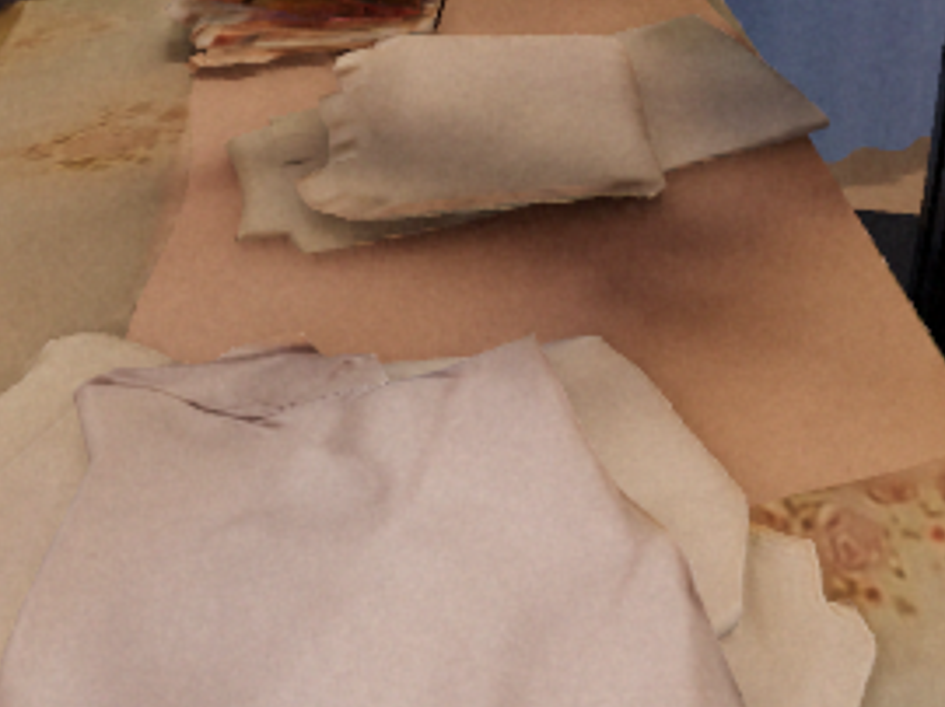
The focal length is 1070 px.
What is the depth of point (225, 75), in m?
1.067
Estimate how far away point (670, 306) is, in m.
0.692
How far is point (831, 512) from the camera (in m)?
0.543
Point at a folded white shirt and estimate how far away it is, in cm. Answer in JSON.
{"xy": [449, 103], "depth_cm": 85.2}
